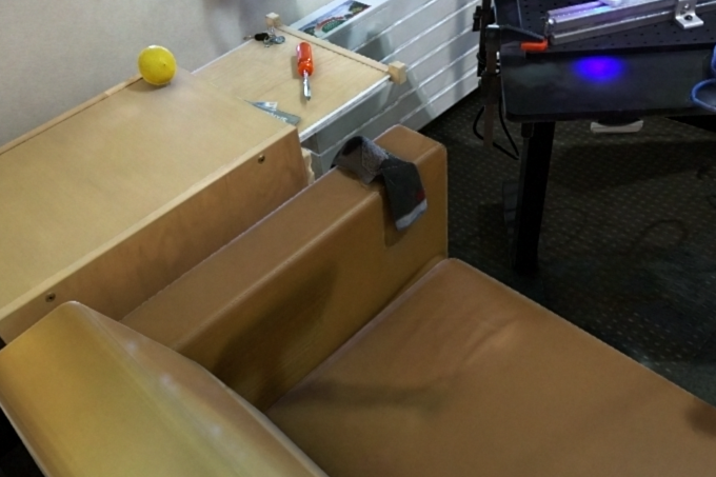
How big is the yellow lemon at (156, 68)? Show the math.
Real size ≈ 6.8 cm
Edges: (156, 46), (156, 85)
Size in the image = 85 − 46 = 39 px
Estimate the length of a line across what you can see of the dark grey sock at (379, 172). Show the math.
Real size ≈ 16.9 cm
Edges: (346, 142), (423, 213)
Size in the image = √((423 − 346)² + (213 − 142)²) = 105 px
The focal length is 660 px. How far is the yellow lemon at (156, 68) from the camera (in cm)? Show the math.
Depth = focal length × real size / size in the image = 660 × 6.8 / 39 = 115.1 cm
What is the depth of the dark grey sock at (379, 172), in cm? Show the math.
Depth = focal length × real size / size in the image = 660 × 16.9 / 105 = 106.2 cm
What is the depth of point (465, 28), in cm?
190.2
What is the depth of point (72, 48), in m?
1.26
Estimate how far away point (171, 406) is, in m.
0.59
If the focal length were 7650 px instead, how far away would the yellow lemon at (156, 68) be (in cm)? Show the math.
Depth = focal length × real size / size in the image = 7650 × 6.8 / 39 = 1333.8 cm
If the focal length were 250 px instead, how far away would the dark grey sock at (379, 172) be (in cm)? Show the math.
Depth = focal length × real size / size in the image = 250 × 16.9 / 105 = 40.2 cm
